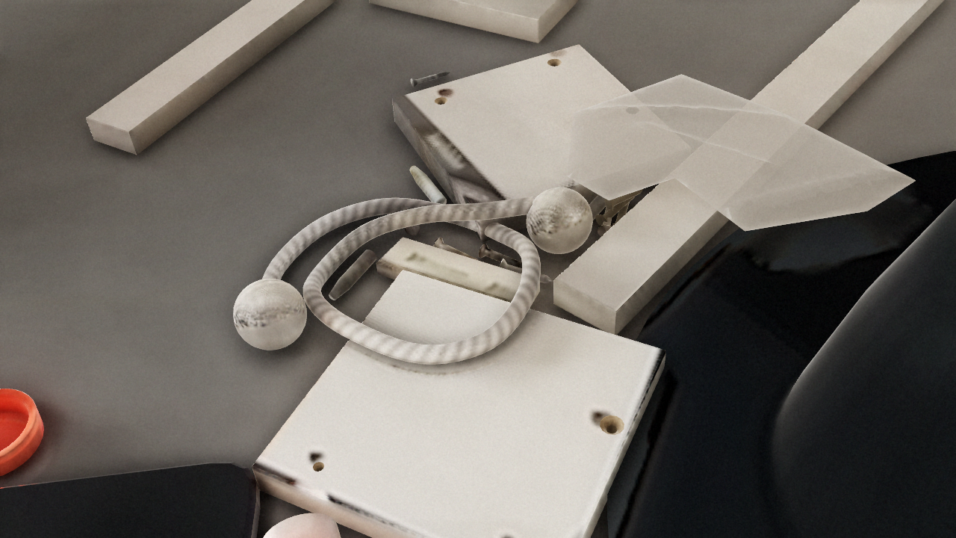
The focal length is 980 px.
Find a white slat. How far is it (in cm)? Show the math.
Location: (601, 280)
Endpoints: (609, 229), (664, 285)
Apparent span = √((664 - 609)² + (285 - 229)²) = 78 px
True span ≈ 3.2 cm
Depth = focal length · true span / apparent span = 980 · 3.2 / 78 = 40.2 cm
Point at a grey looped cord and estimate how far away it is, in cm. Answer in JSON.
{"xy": [548, 223], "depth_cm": 39.6}
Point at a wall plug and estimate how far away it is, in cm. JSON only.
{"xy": [434, 192], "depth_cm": 44.1}
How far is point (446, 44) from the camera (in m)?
0.55
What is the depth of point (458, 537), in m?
0.30
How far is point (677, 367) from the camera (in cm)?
36.1
